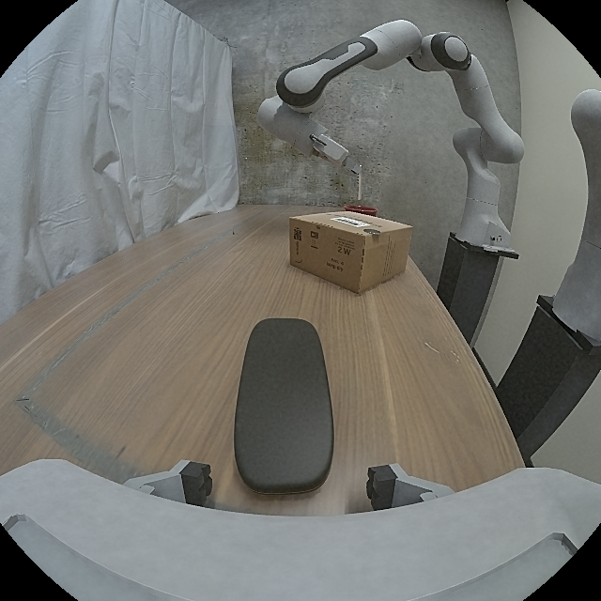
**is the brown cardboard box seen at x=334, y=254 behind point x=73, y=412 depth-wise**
yes

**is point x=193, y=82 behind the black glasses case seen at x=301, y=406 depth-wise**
yes

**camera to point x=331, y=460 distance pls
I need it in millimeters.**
122 mm or so.

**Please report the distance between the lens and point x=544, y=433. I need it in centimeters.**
That's 32 cm.

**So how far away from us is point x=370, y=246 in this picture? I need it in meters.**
Point x=370, y=246 sits about 0.33 m away.

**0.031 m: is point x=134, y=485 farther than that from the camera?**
yes

